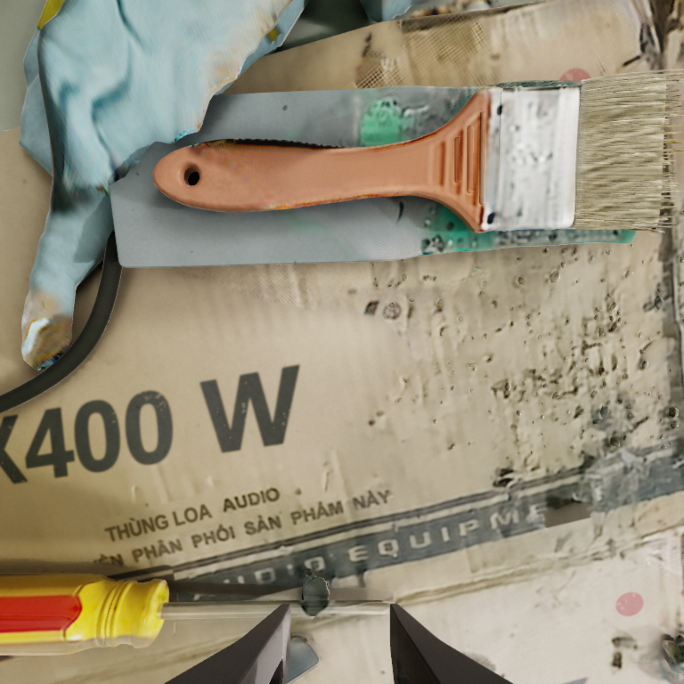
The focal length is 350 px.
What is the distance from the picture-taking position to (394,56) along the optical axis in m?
0.123

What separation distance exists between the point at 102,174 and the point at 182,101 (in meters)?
0.034

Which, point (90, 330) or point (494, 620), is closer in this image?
point (90, 330)

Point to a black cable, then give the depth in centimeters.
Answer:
(100, 308), 12.9 centimeters

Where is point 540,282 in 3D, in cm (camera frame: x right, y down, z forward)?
(7.7, -2.3, 13.6)

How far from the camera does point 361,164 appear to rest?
102mm

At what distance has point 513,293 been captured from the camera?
13.7cm

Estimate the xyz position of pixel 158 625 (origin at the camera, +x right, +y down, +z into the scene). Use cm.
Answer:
(-7.5, 11.7, 14.4)

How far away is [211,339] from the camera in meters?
0.139

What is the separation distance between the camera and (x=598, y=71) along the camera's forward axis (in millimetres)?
125

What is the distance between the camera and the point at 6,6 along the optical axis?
12.8cm

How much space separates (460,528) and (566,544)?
0.049 metres

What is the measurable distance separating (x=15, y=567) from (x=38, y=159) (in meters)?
0.171

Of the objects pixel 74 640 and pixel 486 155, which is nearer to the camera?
pixel 486 155

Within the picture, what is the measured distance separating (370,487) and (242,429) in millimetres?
60

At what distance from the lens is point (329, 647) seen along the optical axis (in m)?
0.162

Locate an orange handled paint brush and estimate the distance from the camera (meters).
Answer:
(514, 172), 0.102 meters

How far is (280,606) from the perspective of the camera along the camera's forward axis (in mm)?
109

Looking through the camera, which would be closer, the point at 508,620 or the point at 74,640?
the point at 74,640
